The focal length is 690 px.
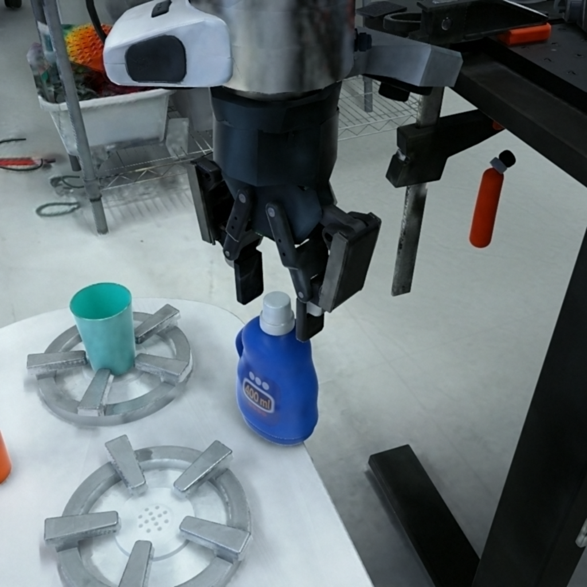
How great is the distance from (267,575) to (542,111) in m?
0.35

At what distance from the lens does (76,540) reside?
0.46 m

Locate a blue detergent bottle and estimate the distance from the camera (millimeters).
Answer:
(284,385), 502 millimeters

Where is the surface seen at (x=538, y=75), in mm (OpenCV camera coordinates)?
(165, -146, 467)

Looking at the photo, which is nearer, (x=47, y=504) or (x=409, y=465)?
(x=47, y=504)

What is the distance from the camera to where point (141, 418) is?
0.57m

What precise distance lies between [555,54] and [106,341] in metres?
0.40

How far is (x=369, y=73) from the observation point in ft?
1.31

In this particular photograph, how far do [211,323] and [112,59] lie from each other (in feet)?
1.14

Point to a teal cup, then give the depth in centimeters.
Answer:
(97, 314), 59.0 centimeters

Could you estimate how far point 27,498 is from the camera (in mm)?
506

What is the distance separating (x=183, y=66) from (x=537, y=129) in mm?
217

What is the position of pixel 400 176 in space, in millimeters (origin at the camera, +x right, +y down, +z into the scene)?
(83, -90, 534)

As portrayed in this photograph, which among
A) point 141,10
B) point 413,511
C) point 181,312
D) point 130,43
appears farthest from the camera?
point 413,511

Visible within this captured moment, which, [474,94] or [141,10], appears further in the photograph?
[474,94]

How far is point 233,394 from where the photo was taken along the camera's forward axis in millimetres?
588

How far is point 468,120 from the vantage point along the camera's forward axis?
52.7 cm

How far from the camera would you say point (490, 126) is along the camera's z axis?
0.53 metres

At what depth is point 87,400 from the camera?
1.792 feet
